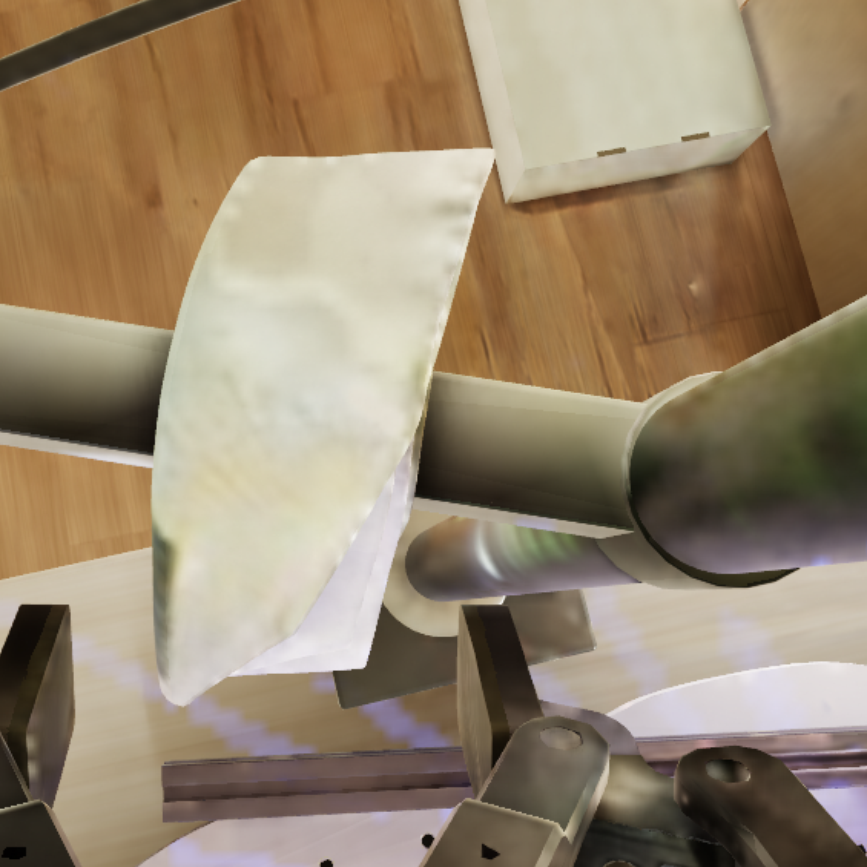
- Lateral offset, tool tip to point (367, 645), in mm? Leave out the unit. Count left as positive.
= -16
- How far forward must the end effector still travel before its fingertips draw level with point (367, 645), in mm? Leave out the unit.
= 5
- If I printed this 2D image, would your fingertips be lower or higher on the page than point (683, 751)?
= higher
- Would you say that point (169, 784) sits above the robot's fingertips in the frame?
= no
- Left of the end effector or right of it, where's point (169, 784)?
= left
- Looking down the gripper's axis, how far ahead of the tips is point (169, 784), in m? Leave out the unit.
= 0.244
